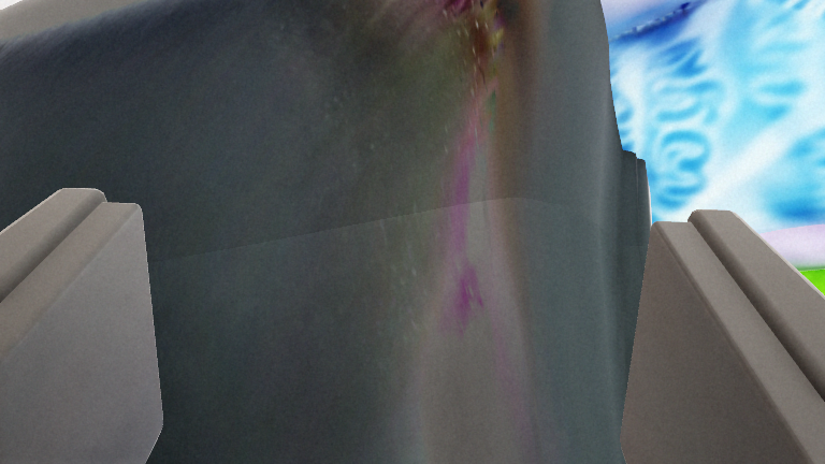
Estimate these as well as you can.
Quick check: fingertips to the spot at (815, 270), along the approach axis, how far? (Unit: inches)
5.3 inches

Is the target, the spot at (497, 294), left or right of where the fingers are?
right

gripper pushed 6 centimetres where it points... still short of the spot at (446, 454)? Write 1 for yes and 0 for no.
0

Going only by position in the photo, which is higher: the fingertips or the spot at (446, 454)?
the fingertips

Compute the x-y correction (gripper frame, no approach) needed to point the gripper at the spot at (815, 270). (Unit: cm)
10.2 centimetres right / 5.7 centimetres down

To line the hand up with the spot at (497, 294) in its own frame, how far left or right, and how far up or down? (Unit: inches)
0.6 inches right / 1.1 inches down

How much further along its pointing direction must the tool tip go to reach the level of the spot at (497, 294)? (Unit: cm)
6.0 centimetres

